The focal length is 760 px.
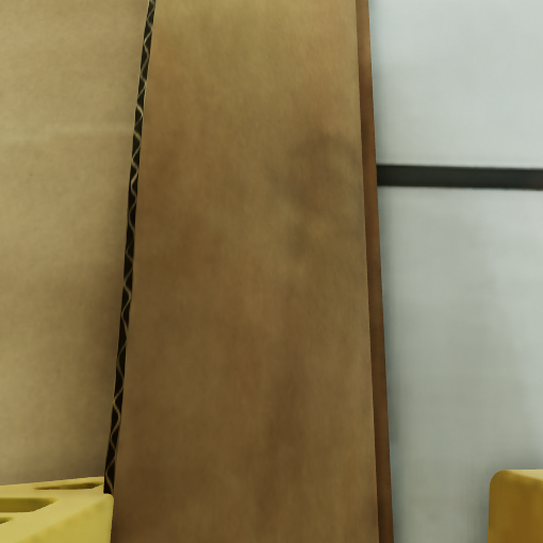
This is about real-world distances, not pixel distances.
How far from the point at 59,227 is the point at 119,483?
0.058 metres

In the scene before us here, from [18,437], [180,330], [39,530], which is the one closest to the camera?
[39,530]

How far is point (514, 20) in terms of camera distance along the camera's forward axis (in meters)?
0.135

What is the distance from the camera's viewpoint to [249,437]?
8.8 centimetres

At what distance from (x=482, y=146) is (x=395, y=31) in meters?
0.027

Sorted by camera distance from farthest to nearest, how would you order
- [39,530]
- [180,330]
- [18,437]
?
[18,437], [180,330], [39,530]

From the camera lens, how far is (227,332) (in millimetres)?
88

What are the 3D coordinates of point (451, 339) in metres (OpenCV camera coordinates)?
(0.027, 0.010, 0.118)

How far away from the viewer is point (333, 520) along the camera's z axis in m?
0.099

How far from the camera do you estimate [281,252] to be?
0.100m

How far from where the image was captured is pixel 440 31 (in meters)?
0.134

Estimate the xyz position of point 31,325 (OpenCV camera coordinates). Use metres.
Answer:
(-0.036, 0.008, 0.116)

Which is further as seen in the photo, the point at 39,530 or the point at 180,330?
the point at 180,330

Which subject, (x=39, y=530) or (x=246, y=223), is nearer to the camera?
(x=39, y=530)

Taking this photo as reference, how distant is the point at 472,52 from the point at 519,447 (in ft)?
0.218

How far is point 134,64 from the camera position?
12.9cm

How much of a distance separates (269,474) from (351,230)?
4.1 cm

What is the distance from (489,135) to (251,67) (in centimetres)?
4.8

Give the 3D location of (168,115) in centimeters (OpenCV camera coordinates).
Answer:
(-1.2, -1.8, 8.6)

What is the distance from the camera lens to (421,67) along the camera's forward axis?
0.132 meters

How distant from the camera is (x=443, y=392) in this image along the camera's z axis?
11.6 centimetres

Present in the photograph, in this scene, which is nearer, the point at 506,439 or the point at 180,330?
the point at 180,330
